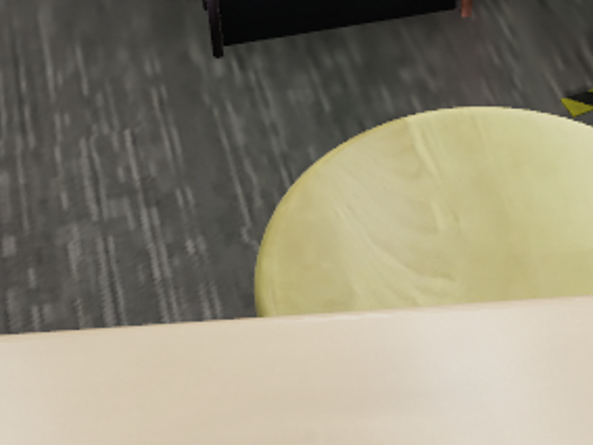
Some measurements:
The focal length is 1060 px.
Q: which of the spot at pixel (257, 90) and the spot at pixel (291, 272) does the camera see from farther away
A: spot at pixel (257, 90)
Q: Guess how far the spot at pixel (556, 24) is from the lens. Measure in metres.
A: 1.99
Q: Taking 3.3 m as the threshold, is the spot at pixel (535, 82) beyond it from the camera? (yes/no)
A: No.
Q: The spot at pixel (57, 69) vs the spot at pixel (124, 291): how much deeper into the scene is the first, in metres?
A: 0.35
Q: Find the depth of the spot at pixel (170, 164). Measure in metres.
A: 1.78
